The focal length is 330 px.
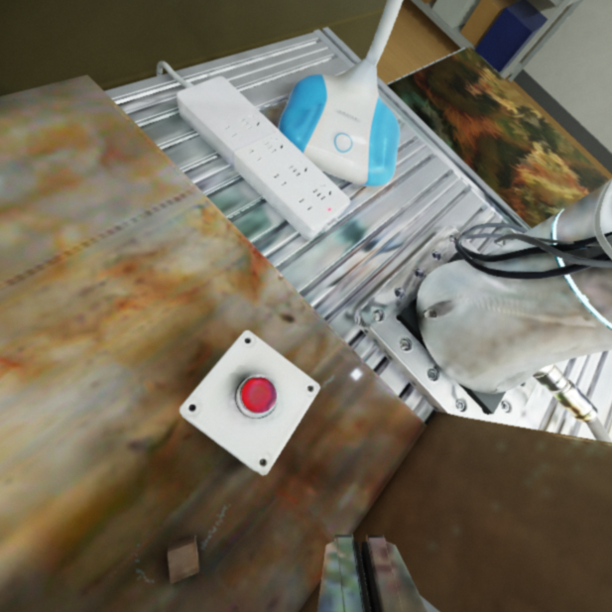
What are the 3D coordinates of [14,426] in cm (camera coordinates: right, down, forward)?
(-22.4, 9.2, 25.4)

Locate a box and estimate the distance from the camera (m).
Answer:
(246, 404), 0.215 m

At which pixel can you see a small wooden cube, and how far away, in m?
(181, 554), 0.241 m

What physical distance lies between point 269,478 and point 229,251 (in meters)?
0.231

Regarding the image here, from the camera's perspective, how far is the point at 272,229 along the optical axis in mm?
401

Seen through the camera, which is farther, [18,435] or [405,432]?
[405,432]

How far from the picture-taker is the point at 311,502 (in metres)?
0.297

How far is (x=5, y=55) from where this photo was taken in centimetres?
41.0

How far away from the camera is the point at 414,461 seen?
324 mm

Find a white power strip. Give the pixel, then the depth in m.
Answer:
(240, 131), 0.388 m

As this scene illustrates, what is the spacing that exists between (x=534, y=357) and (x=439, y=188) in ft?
1.024

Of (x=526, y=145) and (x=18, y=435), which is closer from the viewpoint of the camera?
(x=18, y=435)

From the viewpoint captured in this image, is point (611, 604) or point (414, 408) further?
point (414, 408)

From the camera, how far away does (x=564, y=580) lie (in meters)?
0.185

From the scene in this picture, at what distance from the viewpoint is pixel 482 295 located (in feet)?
1.019

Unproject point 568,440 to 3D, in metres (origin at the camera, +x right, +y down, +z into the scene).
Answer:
(0.202, 0.103, 0.250)

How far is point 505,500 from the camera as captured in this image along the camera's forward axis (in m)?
0.241

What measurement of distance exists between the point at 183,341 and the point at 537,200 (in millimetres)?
1053

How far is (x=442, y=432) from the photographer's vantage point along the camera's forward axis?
1.094 feet
